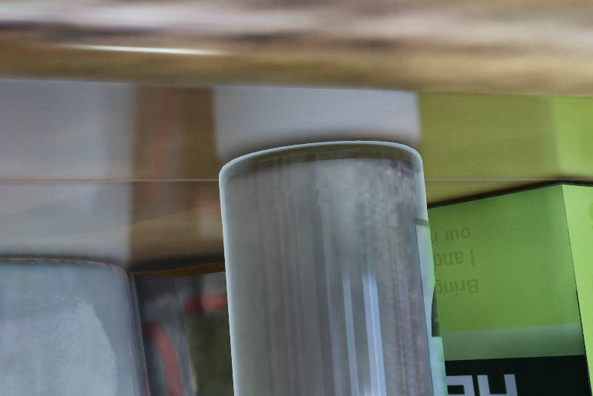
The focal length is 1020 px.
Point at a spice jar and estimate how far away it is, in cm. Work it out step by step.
Position in the image: (328, 205)
Opposite edges: (228, 308), (436, 293)
Apparent size = sqrt((436 - 228)^2 + (308 - 293)^2) = 209 px
Physical size ≈ 4.1 cm
Distance = focal length * physical size / apparent size = 1020 * 4.1 / 209 = 20.0 cm
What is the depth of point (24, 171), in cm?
21.6
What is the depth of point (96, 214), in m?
0.28
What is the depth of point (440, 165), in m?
0.24
